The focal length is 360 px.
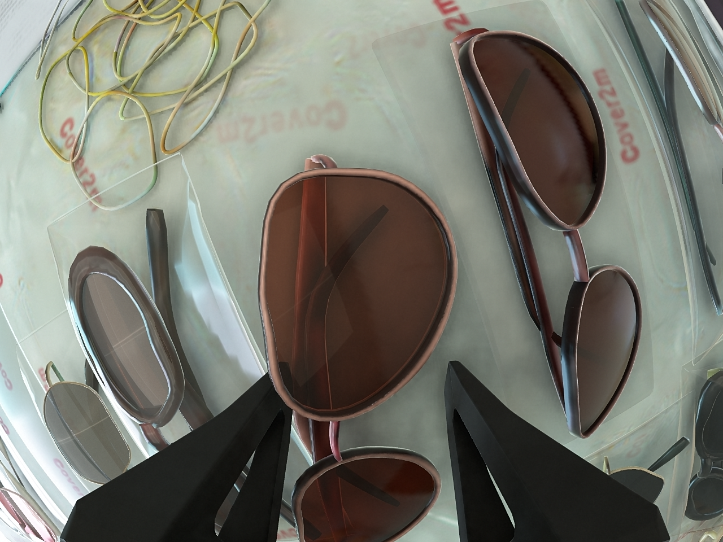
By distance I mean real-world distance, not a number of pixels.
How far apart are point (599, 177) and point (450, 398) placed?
0.273ft

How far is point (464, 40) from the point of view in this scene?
90 millimetres

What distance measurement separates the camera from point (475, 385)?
8.6cm

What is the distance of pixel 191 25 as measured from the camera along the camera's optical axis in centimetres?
10.3

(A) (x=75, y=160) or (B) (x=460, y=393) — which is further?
(A) (x=75, y=160)

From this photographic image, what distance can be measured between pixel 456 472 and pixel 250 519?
0.193 ft

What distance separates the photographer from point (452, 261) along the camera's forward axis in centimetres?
9.7

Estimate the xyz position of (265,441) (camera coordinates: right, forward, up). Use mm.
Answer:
(-27, 93, -49)

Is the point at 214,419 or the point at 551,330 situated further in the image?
the point at 551,330

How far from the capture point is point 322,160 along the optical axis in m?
0.082

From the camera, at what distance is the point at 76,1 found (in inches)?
3.92

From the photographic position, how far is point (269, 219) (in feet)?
0.241

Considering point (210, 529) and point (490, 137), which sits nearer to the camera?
point (210, 529)

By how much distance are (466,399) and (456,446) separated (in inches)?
0.77

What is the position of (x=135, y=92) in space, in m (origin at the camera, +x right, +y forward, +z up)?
(-0.087, 0.108, 0.069)

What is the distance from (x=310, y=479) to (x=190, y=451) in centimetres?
4.0

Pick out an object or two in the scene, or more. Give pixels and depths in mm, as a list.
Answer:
- oval sunglasses [155, 304]: 95 mm
- brown aviator sunglasses [329, 262]: 80 mm
- yellow rubber bands [213, 56]: 106 mm

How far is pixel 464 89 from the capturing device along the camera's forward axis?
0.326 feet
